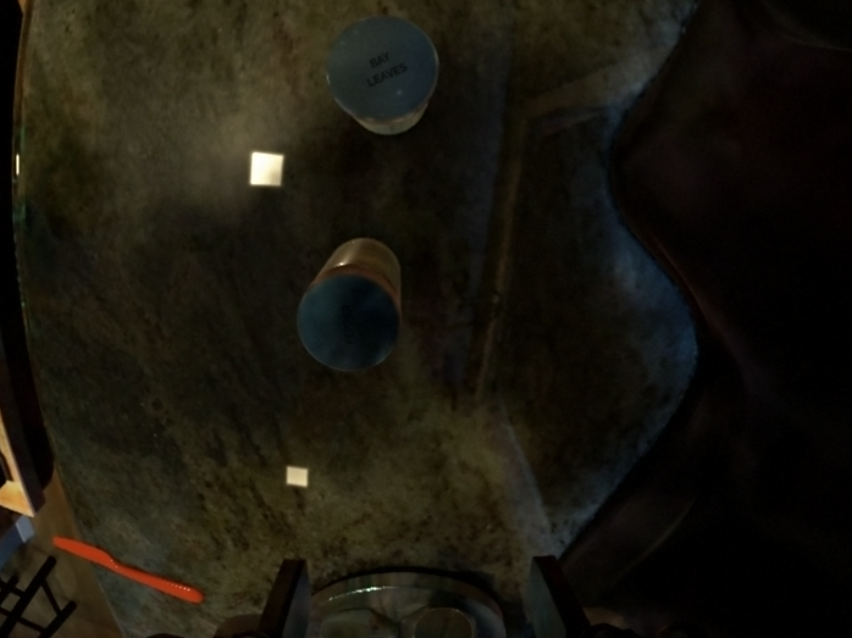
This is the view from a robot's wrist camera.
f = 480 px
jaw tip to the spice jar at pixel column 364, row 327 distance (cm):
10
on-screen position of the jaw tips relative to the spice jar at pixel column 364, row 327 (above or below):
below
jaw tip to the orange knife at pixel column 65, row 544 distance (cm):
44
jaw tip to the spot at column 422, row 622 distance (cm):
22
